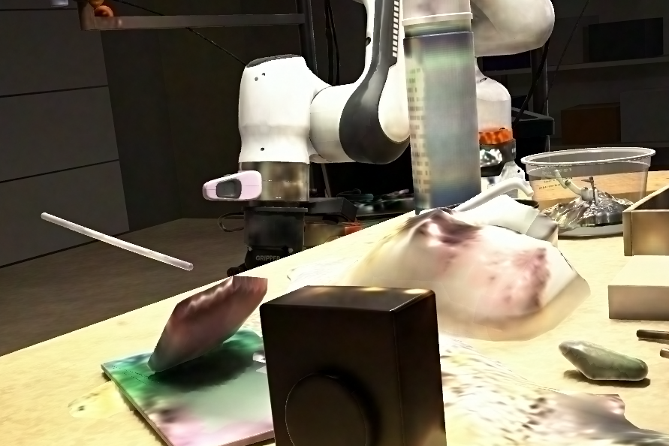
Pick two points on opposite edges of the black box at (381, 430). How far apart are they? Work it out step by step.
Real size ≈ 4.6 cm
Opposite edges: (274, 443), (445, 423)
Size in pixels = sqrt((445 - 274)^2 + (443 - 423)^2) = 172 px
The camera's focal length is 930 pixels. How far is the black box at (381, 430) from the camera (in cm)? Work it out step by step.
Depth = focal length * real size / size in pixels = 930 * 4.6 / 172 = 24.9 cm
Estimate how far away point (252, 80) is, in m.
1.106
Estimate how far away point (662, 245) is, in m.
0.683
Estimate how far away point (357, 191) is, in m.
1.779
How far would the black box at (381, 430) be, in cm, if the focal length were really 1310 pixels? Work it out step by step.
Depth = focal length * real size / size in pixels = 1310 * 4.6 / 172 = 35.0 cm
